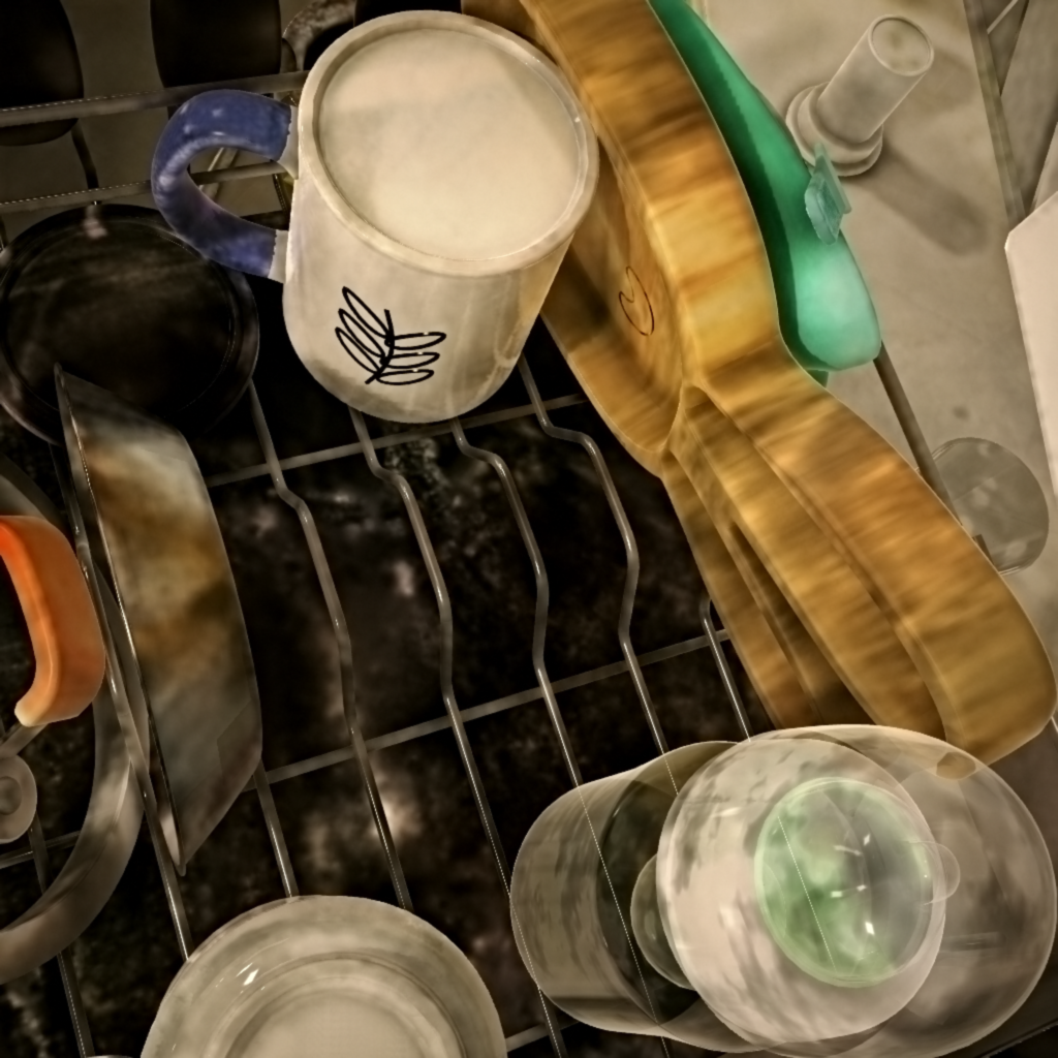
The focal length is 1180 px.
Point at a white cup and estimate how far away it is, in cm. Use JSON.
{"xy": [409, 197], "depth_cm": 30.4}
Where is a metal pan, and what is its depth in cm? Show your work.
Pixel: (162, 547)
Endpoints: (118, 394), (226, 813)
Size in pixels = √((226 - 118)² + (813 - 394)²) = 433 px
Actual size ≈ 10.3 cm
Distance = focal length × actual size / size in pixels = 1180 × 10.3 / 433 = 28.1 cm
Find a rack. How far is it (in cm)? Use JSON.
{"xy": [287, 878], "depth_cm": 33.5}
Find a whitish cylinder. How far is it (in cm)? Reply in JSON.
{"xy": [873, 74], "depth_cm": 49.5}
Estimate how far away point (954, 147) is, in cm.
56.6
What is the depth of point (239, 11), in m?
0.34
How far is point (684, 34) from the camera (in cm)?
29.5
